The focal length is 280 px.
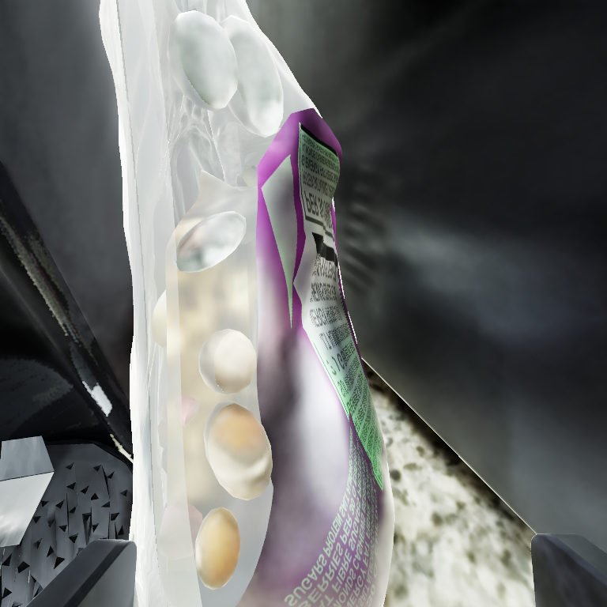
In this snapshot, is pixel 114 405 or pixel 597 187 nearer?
pixel 597 187

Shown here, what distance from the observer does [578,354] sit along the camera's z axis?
0.274 ft

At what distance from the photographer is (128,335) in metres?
0.08

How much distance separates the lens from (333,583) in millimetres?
64

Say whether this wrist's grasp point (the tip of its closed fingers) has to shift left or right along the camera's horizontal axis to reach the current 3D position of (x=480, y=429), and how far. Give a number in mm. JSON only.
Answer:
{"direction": "right", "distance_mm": 69}

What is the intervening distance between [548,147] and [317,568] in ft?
0.39

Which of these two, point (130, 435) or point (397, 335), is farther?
point (397, 335)

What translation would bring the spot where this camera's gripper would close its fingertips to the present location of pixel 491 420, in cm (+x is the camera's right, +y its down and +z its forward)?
(6.9, -0.8, 5.0)

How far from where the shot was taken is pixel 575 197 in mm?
74

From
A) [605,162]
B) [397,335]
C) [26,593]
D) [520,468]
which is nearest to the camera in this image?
[605,162]

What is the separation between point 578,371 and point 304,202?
95 mm

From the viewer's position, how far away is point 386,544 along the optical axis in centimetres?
7.7

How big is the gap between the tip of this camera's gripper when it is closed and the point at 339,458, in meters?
0.02

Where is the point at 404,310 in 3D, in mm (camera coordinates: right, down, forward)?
(49, 3, 138)

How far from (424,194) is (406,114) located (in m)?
0.03

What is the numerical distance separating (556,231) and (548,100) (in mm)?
33

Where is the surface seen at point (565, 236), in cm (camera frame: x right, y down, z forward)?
(7.2, -1.8, 7.8)

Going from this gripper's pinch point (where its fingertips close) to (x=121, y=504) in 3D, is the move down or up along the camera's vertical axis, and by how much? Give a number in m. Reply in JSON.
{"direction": "down", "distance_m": 0.021}

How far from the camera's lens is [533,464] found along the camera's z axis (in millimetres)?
106

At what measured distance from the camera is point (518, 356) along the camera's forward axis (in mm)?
98

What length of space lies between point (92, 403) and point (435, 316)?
14.3cm

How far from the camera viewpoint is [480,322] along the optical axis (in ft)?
0.35

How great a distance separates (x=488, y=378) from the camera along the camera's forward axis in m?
0.11

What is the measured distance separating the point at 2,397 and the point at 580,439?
0.658 feet

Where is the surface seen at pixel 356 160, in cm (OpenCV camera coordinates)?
(2.5, -6.8, 13.5)

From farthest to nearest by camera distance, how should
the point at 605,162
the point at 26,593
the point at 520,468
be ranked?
the point at 520,468 > the point at 26,593 > the point at 605,162
